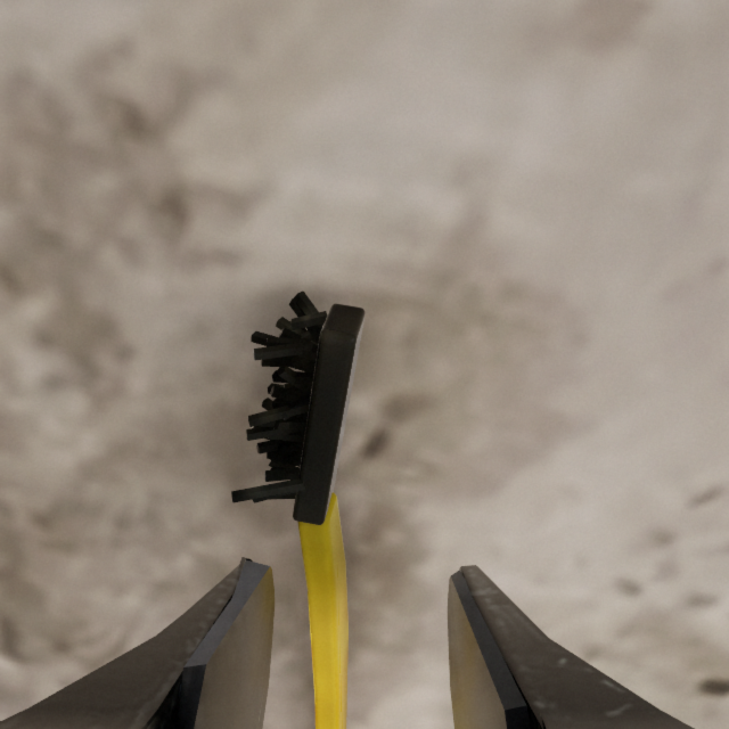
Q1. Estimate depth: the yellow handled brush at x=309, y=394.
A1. Approx. 0.125 m

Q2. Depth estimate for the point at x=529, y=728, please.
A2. Approx. 0.083 m

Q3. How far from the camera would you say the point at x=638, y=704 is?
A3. Approx. 0.083 m

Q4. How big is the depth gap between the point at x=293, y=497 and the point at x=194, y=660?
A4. Approx. 0.040 m

